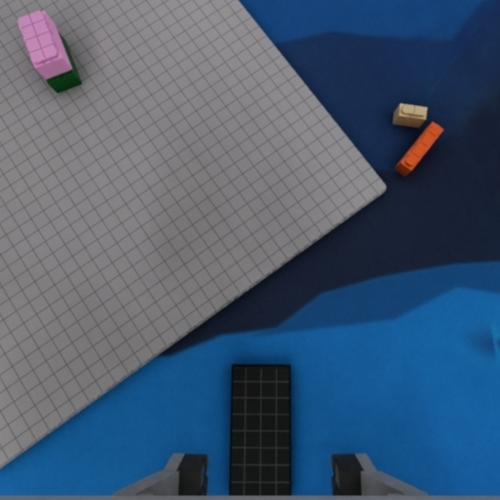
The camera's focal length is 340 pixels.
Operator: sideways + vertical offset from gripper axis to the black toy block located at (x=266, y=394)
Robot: left by 0.2 cm and up by 2.3 cm
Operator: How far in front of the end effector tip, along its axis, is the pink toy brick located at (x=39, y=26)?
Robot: 0.7 cm
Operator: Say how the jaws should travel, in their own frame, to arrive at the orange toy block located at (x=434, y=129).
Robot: right by 9.3 cm, up by 16.6 cm and forward by 2.2 cm
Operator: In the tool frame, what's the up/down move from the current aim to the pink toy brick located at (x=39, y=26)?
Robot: up by 21.8 cm
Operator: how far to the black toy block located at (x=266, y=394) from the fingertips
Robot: 3.6 cm
